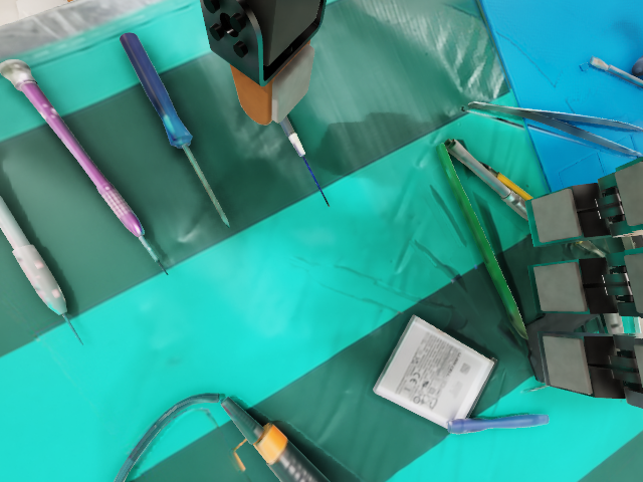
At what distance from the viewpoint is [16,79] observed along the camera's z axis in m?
0.139

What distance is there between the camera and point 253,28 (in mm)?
80

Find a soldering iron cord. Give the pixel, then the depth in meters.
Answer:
[151, 431], 0.162 meters

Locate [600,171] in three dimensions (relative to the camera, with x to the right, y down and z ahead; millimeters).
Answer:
(195, -49, 214)

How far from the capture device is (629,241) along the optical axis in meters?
0.211

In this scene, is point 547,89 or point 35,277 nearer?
point 35,277

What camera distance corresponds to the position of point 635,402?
139mm

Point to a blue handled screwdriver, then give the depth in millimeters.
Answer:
(132, 45), 148 millimeters

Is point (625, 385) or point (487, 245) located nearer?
point (625, 385)

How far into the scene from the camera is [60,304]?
151 mm

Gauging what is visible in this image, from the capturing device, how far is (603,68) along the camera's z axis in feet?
0.679

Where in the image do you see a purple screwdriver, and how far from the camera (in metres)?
(17, 75), 0.140 metres

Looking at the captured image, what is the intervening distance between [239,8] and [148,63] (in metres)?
0.102

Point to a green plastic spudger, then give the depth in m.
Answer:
(446,167), 0.189 m

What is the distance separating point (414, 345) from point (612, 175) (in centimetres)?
13.6

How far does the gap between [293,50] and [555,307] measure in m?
0.186

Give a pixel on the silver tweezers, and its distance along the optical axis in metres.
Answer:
(543, 117), 0.195 metres

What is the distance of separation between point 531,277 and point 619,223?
0.051 m

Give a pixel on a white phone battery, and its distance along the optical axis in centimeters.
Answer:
(457, 384), 19.7 centimeters

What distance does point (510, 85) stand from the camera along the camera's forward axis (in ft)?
0.652

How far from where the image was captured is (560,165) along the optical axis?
0.678 feet

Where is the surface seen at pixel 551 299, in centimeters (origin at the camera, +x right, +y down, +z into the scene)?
(13.0, 3.3, 17.4)

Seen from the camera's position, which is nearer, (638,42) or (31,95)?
(31,95)
